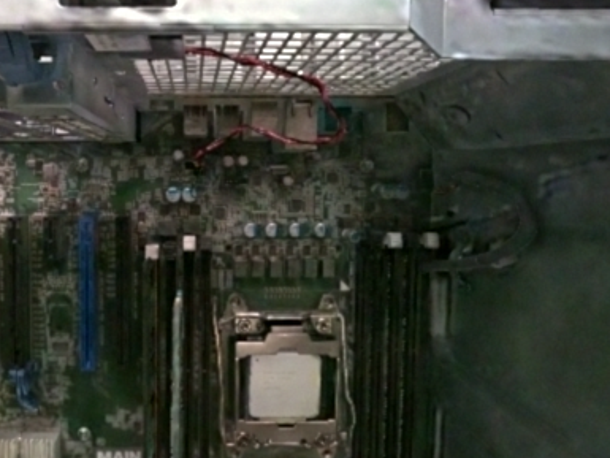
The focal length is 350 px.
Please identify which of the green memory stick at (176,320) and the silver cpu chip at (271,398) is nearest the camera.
The green memory stick.
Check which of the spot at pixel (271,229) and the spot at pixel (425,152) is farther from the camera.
The spot at pixel (425,152).
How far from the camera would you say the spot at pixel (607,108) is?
0.129 m.
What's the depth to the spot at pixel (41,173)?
0.166 m.
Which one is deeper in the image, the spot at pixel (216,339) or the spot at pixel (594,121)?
The spot at pixel (216,339).
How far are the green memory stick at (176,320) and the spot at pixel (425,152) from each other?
0.184 m.
